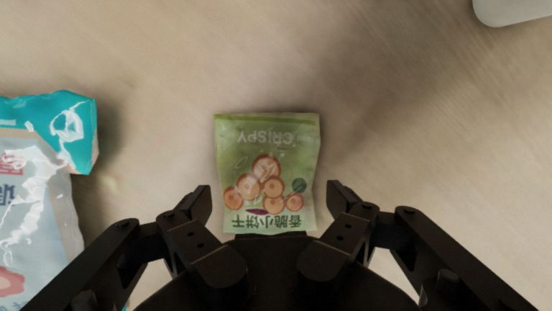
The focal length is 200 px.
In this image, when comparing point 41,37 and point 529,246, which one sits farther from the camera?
point 529,246

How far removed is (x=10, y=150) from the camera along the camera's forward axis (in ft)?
0.438

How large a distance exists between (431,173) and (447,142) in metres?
0.034

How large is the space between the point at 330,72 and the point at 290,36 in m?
0.046

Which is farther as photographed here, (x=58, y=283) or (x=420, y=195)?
(x=420, y=195)

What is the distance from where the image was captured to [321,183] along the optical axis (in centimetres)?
19.9

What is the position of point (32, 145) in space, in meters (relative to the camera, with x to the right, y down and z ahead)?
(-0.167, -0.007, 0.137)

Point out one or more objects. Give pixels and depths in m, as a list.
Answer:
- small green snack bag (274,161): 0.161 m

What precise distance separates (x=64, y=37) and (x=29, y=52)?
3.1cm

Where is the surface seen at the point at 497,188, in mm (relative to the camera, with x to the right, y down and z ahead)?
(234, 35, 210)

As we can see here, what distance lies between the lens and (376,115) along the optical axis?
18.5 centimetres

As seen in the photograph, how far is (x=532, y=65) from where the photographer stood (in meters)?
0.180

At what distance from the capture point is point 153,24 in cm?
15.8

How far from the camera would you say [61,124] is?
0.453 ft

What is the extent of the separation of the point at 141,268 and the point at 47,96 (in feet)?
0.446

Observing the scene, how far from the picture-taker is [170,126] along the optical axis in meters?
0.178

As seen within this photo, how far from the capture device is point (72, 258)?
0.167 meters

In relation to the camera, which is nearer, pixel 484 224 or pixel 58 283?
pixel 58 283
